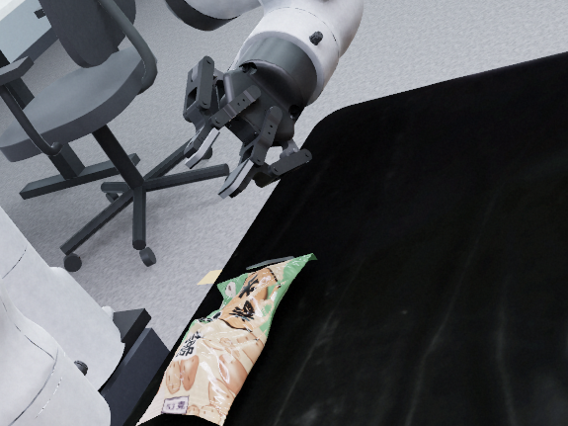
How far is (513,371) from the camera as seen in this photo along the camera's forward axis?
2.176 feet

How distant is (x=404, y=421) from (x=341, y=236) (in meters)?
0.287

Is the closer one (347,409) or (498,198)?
(347,409)

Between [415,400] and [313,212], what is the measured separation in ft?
1.146

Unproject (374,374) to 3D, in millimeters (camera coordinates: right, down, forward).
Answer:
(71, 126, 738)

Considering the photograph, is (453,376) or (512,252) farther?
(512,252)

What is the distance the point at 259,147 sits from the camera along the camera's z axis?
32.58 inches

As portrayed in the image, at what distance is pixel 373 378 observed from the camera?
0.735 metres

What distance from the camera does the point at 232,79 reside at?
848 millimetres

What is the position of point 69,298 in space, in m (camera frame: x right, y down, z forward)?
(-0.204, 0.082, 0.925)

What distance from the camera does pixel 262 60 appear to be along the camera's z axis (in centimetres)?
86.0

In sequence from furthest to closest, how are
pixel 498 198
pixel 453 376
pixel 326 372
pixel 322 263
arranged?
1. pixel 322 263
2. pixel 498 198
3. pixel 326 372
4. pixel 453 376

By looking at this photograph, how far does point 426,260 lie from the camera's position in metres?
0.828

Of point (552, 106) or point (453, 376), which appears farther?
point (552, 106)

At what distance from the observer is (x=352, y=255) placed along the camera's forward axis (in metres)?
0.896

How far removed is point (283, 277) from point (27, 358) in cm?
45.0

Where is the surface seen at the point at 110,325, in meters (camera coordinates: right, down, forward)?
(-0.174, 0.113, 0.967)

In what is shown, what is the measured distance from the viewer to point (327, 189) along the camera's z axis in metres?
1.030

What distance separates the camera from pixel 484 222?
83.0 cm

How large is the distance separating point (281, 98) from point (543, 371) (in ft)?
1.186

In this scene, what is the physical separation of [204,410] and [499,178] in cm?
34.4

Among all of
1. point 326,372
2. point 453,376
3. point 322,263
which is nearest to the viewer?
point 453,376

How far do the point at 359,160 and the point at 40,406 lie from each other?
66.1 centimetres
